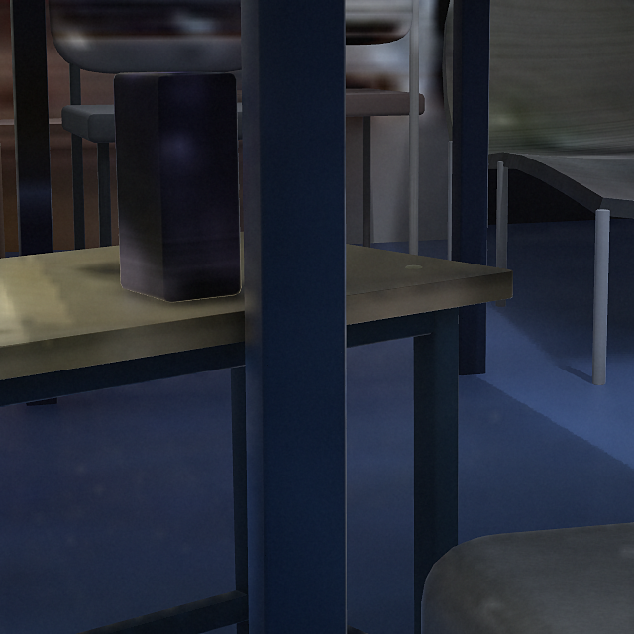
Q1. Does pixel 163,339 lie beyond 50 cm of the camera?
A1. yep

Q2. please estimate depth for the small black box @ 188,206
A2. 97.9 cm

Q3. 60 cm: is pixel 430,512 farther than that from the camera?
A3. yep

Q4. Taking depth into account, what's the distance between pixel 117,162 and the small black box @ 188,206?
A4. 6.8 cm

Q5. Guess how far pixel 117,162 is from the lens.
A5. 101.8 cm

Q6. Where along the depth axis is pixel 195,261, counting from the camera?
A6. 98.6 cm

